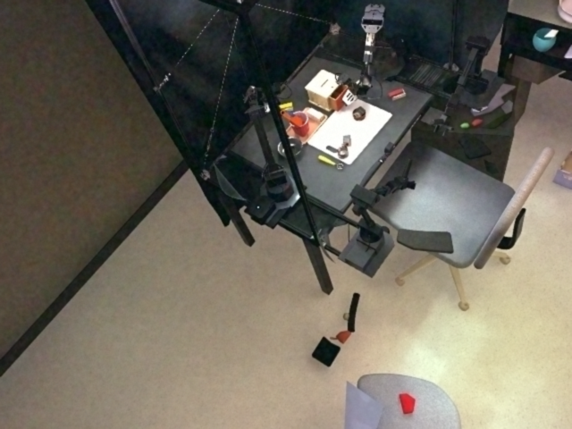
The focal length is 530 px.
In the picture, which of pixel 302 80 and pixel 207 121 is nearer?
pixel 207 121

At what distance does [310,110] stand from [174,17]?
2.916 ft

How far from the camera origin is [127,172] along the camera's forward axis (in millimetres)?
3364

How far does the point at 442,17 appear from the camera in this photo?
254.8cm

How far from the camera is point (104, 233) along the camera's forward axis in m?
3.437

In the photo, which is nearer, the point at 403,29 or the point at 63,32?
the point at 63,32

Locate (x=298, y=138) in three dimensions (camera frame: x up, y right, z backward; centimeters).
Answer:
(39.7, 6.3, -274.8)

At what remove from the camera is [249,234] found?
10.766ft

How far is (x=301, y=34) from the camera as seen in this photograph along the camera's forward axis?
9.506 feet

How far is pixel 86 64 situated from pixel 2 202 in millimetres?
842

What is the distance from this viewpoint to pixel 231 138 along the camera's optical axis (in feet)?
9.258

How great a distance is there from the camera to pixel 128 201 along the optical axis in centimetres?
348.2

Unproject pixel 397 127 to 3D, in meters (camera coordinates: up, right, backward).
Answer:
(0.437, 0.558, -2.652)

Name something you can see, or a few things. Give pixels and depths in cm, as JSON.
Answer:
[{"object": "white cutting board", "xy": [336, 128], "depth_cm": 272.3}, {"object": "red cup", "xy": [304, 130], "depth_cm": 268.5}]

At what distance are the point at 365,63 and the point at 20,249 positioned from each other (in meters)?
2.130

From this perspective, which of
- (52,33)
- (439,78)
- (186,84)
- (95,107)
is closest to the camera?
(186,84)

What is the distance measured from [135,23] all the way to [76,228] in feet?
5.316

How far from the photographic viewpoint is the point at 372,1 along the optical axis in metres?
2.783
